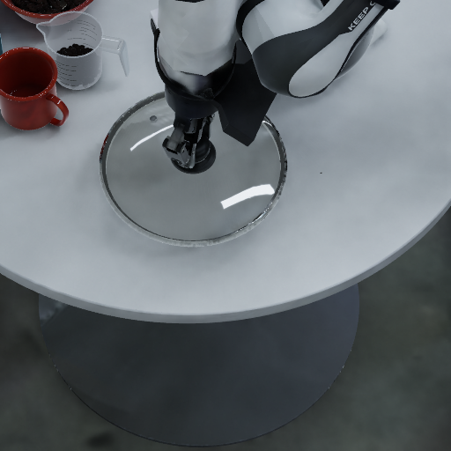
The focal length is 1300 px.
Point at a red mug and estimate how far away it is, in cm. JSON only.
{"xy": [31, 89], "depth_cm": 184.3}
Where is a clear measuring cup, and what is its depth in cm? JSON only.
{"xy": [82, 33], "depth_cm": 184.8}
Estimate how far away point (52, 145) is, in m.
1.799
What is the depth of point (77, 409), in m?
2.398
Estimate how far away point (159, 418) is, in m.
2.381
